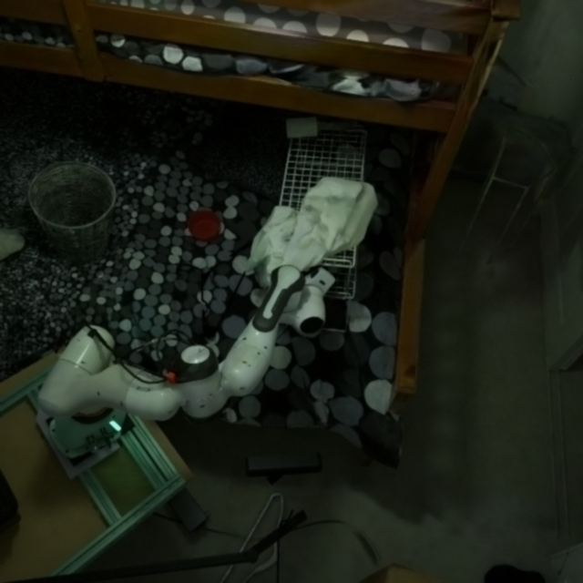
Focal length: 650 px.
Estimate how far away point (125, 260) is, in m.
2.293
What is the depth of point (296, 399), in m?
2.218
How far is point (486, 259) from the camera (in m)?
3.310
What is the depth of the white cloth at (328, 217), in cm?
202.9
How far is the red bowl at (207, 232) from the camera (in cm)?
236.4
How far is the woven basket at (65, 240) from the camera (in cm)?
218.6
